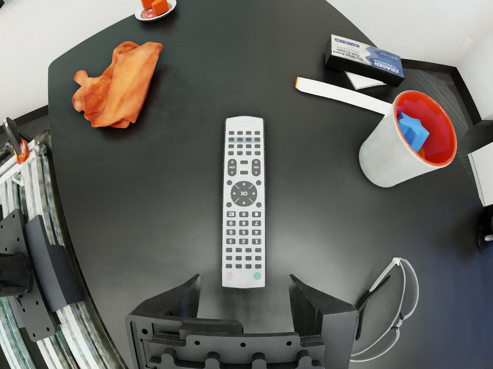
<question>I'm the arm. In my wrist camera, how far is the point at (351, 234) above or below where I'm pointing?
1: 2 cm up 2: 2 cm down</question>
<answer>1</answer>
<question>The orange cloth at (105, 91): how do the jaws need to move on all three axes to get there?
1: 21 cm to the left; 23 cm down; 12 cm forward 2: 21 cm to the right; 23 cm up; 12 cm forward 3: 21 cm to the left; 23 cm up; 12 cm forward 4: 21 cm to the right; 23 cm down; 12 cm forward</question>
<answer>3</answer>
<question>Is my end effector aligned on the remote control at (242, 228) inside 2 cm?
1: No 2: Yes</question>
<answer>1</answer>
<question>The clear safety glasses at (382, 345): how far in front of the fingers, along the direction the hand points?
1: 13 cm 2: 8 cm 3: 22 cm 4: 5 cm</question>
<answer>4</answer>
<question>how far should the hand go to the side and up or down to be in front of the eraser box at (379, 69)
1: 20 cm to the right; 26 cm up 2: 20 cm to the left; 26 cm down 3: 20 cm to the left; 26 cm up 4: 20 cm to the right; 26 cm down</question>
<answer>1</answer>
